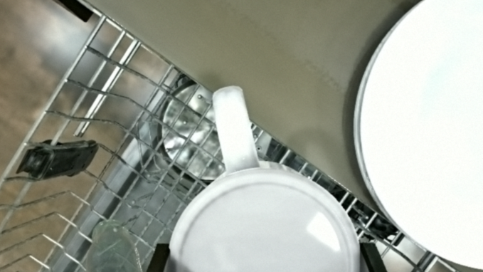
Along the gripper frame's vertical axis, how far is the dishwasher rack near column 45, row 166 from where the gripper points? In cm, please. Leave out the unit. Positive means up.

-8.1

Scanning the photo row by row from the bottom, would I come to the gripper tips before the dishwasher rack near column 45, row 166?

yes

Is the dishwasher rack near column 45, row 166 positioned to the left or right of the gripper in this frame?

left

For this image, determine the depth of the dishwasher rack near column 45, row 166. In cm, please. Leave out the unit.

50.9

